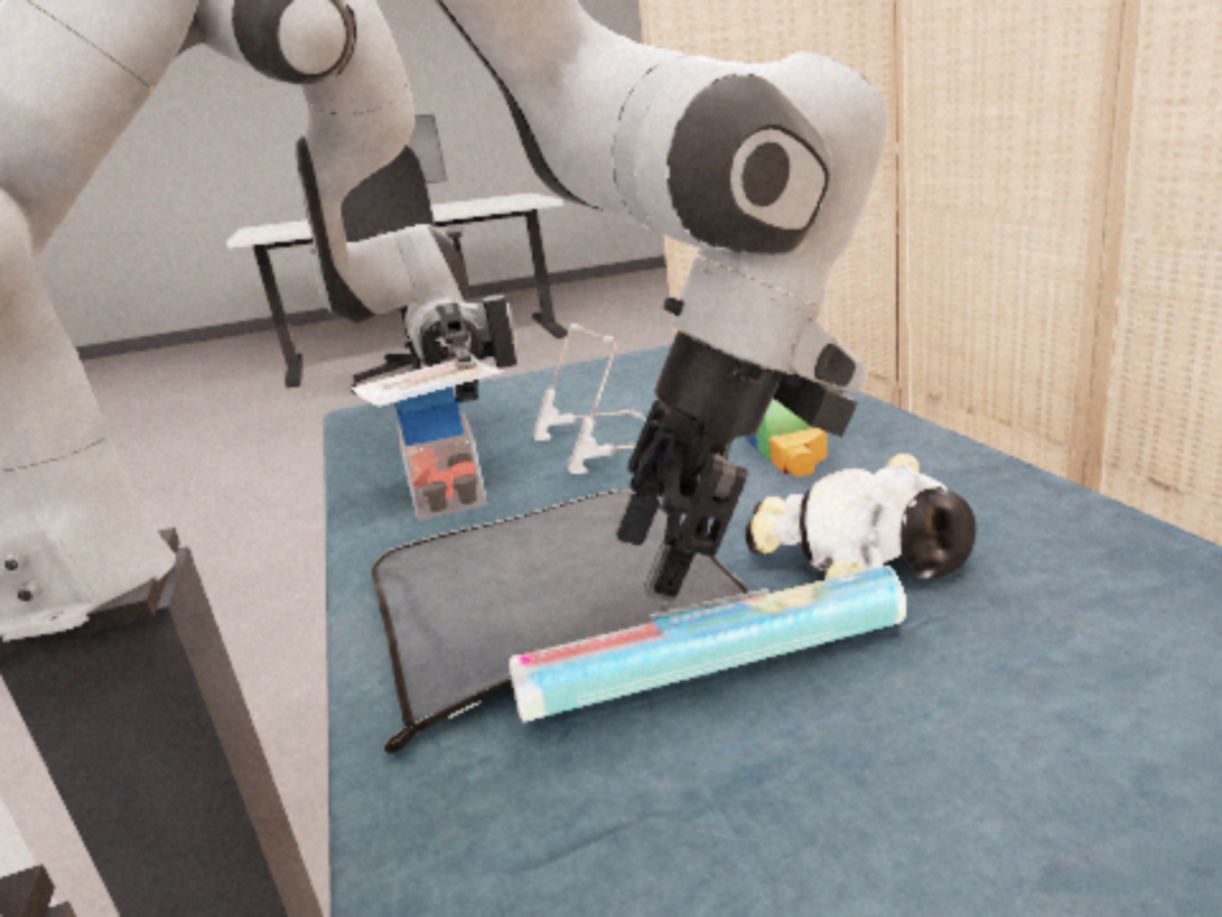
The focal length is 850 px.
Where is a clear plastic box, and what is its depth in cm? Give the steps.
Location: (434, 487)
Opposite edges: (407, 474), (478, 458)
Apparent size = sqrt((478 - 407)**2 + (474 - 458)**2) = 73 px
Actual size ~ 7.4 cm
Depth = focal length * actual size / apparent size = 850 * 7.4 / 73 = 86.2 cm
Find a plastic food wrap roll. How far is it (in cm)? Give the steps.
Location: (841, 610)
Opposite edges: (514, 687), (900, 585)
Apparent size = sqrt((900 - 514)**2 + (687 - 585)**2) = 399 px
Actual size ~ 29.0 cm
Depth = focal length * actual size / apparent size = 850 * 29.0 / 399 = 61.8 cm
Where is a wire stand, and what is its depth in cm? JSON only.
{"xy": [584, 444], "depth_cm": 99.5}
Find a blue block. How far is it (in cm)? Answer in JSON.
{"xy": [431, 408], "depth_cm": 90.3}
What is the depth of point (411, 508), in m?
0.95
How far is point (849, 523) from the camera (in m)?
0.71
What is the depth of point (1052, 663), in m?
0.60
